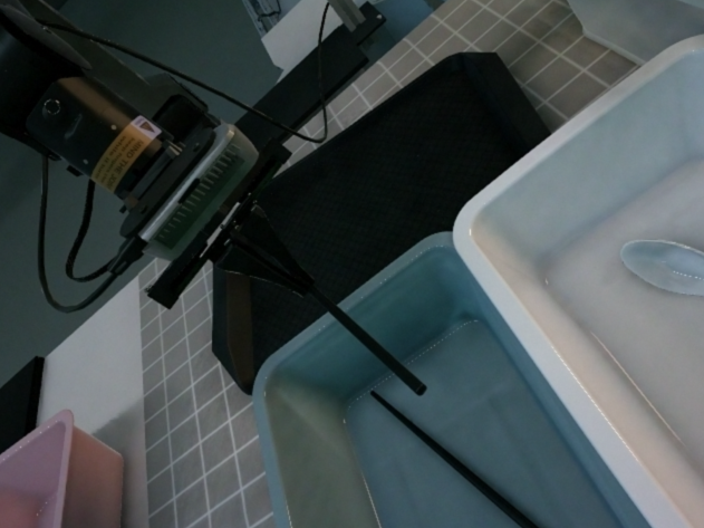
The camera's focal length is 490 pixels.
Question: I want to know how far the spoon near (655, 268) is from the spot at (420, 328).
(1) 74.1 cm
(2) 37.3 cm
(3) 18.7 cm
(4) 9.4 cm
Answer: 3

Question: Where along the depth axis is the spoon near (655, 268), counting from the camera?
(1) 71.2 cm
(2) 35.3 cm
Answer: 2

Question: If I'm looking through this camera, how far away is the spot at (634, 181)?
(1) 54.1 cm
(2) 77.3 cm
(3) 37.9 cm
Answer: 3

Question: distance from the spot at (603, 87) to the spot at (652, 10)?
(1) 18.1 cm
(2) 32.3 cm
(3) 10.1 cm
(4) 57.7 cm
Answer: 3

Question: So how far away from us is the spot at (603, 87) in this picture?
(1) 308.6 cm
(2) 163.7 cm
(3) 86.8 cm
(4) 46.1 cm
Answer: 4

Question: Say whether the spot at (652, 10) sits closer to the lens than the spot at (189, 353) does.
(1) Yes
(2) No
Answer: 1

